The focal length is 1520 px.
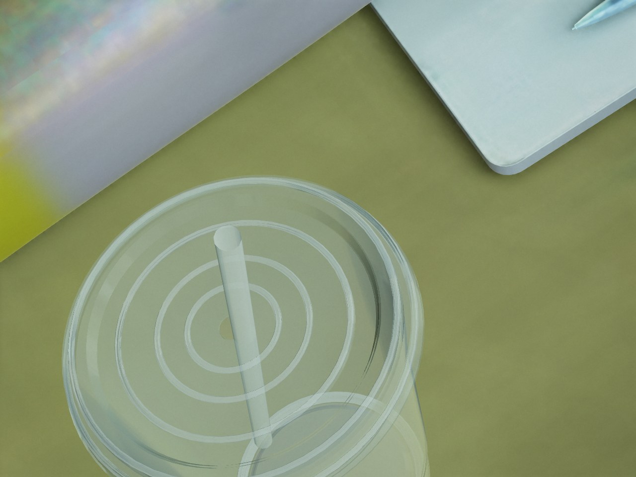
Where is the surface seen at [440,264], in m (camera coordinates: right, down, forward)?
(0.042, 0.009, 0.515)

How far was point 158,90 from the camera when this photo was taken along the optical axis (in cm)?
50.6

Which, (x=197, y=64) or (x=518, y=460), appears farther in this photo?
(x=197, y=64)

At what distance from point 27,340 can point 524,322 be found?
0.575 ft

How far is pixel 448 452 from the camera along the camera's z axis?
0.482 m

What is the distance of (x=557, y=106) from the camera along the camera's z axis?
20.17 inches

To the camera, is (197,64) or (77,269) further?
(77,269)

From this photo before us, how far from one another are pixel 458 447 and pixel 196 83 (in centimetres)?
15.0

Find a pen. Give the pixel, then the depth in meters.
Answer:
(614,7), 0.516 meters

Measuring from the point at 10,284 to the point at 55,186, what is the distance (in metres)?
0.057

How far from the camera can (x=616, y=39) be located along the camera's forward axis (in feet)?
1.698

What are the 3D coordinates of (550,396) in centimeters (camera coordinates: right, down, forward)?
(7.4, 5.0, 48.3)

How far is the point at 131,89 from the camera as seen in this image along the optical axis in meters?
0.500

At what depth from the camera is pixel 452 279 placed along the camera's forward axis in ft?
1.677

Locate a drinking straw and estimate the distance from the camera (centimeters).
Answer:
(236,287), 34.3 centimeters

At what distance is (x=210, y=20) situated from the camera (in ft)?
1.633

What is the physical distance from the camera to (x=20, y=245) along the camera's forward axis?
527 mm

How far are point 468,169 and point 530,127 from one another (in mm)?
30
